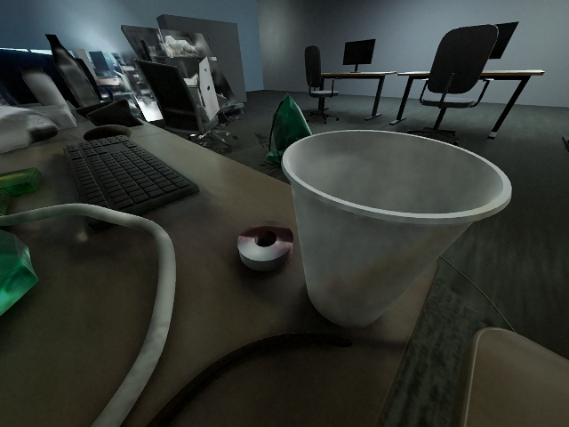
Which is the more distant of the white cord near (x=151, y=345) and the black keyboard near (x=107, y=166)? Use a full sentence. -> Between the white cord near (x=151, y=345) and the black keyboard near (x=107, y=166), the greater distance from the camera belongs to the black keyboard.
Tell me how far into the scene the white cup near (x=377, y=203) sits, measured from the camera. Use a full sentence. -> The white cup near (x=377, y=203) has a depth from the camera of 13.6 cm.
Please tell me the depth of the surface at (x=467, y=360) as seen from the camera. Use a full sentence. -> Measured from the camera, the surface at (x=467, y=360) is 12.2 cm away.
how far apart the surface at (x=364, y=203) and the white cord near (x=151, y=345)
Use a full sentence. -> Taking depth into account, the surface at (x=364, y=203) and the white cord near (x=151, y=345) are 16.7 cm apart.
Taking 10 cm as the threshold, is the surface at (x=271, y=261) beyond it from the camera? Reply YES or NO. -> YES
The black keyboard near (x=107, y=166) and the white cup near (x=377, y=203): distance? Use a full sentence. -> The straight-line distance between the black keyboard near (x=107, y=166) and the white cup near (x=377, y=203) is 44.8 cm.
